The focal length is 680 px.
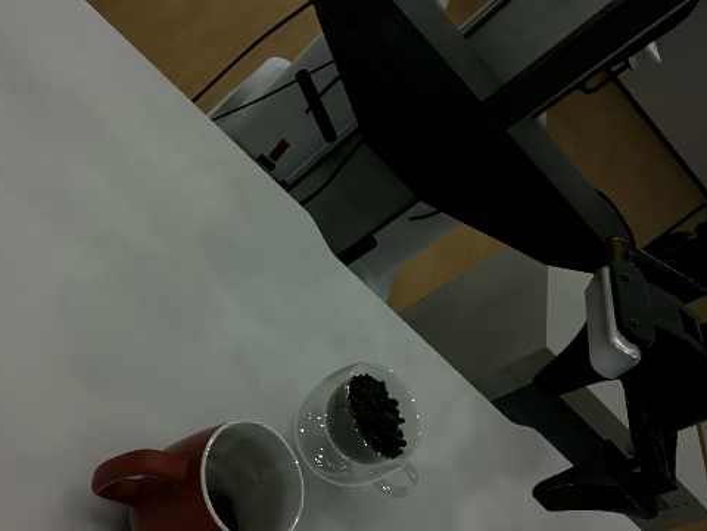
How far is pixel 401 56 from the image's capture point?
86.7 centimetres

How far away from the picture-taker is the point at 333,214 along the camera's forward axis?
119.0 centimetres

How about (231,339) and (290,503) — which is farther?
(231,339)

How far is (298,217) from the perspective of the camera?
748 millimetres

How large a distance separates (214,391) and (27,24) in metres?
0.370

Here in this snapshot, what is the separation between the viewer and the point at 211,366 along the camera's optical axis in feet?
1.848

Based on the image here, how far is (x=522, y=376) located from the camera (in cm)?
137.3

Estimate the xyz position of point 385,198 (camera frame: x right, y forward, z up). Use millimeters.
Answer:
(53, 1144, 113)

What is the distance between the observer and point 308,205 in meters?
1.192

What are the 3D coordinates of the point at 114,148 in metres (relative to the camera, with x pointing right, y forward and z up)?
(-0.215, 0.606, 0.105)

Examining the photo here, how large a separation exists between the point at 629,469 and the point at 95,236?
1.400 ft

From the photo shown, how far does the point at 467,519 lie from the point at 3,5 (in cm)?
66.0

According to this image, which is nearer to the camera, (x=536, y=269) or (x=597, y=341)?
(x=597, y=341)

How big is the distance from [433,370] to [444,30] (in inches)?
18.02

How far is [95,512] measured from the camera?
439 millimetres

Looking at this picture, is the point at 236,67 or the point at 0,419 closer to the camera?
the point at 0,419

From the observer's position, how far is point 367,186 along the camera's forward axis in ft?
3.739

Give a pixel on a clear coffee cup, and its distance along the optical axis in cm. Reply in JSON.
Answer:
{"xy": [338, 453], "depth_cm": 53.7}

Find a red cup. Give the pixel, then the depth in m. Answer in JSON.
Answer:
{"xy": [184, 477], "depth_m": 0.408}
